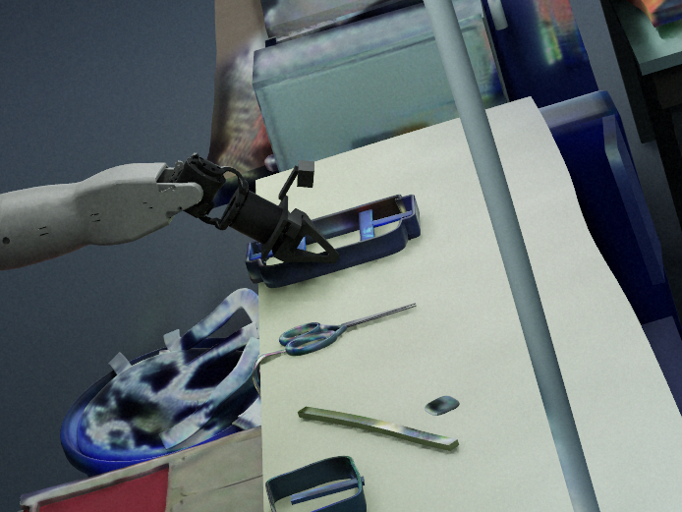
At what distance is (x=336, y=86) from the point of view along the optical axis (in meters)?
5.438

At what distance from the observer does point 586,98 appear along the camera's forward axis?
4.762m

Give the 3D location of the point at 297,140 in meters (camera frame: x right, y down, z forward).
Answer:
(-0.079, -0.211, 5.470)

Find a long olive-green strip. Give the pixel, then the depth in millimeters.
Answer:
[342, 420], 3679 millimeters

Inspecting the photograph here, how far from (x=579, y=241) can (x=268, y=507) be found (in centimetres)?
70.1

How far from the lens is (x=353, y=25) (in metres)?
5.606

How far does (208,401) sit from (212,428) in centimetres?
5.6

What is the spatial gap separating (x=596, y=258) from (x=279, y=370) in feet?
1.440

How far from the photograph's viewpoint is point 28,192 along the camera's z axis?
415.3 centimetres

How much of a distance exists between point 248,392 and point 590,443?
2510mm

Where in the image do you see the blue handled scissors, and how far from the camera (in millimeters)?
(288, 341), 3976 millimeters

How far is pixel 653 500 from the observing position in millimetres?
3252

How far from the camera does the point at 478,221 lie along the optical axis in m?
4.198

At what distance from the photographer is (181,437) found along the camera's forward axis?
5.804m

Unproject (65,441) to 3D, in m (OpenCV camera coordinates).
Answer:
(-0.545, 0.367, 5.955)

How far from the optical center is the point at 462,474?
11.347ft

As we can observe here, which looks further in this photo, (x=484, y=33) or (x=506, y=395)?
(x=484, y=33)

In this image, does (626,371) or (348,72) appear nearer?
(626,371)

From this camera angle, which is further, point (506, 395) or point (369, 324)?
point (369, 324)
